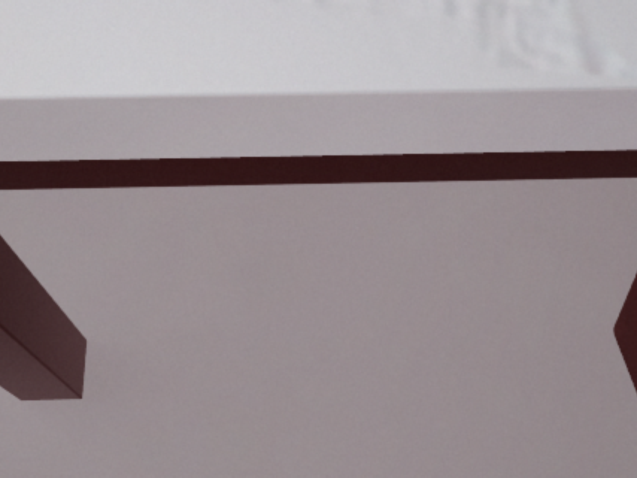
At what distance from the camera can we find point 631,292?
0.109 metres

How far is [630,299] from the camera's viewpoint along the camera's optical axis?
0.359 feet

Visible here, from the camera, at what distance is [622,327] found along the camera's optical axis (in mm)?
112

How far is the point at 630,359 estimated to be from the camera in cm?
10.9

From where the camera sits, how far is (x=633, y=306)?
108mm

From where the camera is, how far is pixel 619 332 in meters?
0.113

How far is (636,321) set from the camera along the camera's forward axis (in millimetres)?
108

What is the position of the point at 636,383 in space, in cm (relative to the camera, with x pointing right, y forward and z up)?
(4.3, 10.8, -2.0)

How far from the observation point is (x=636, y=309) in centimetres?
10.8

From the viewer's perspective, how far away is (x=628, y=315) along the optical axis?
110 mm
